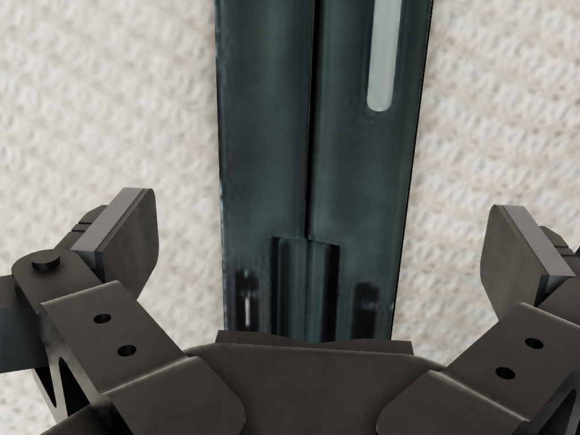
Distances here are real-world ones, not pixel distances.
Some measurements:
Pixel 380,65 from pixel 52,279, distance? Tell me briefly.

It comes to 11.2 centimetres.

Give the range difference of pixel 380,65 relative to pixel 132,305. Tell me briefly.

8.4 centimetres more distance.

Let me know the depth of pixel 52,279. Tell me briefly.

Maybe 10.3 centimetres.

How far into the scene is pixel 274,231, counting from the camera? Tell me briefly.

It's roughly 19.7 centimetres from the lens.

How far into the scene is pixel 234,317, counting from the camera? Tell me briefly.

The camera is 21.4 centimetres from pixel 234,317.

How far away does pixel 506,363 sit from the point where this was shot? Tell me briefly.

Pixel 506,363 sits about 7.7 centimetres away.

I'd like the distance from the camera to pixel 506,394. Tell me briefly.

About 7.2 centimetres from the camera.

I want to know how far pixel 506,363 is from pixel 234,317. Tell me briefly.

About 14.6 centimetres, straight-line.

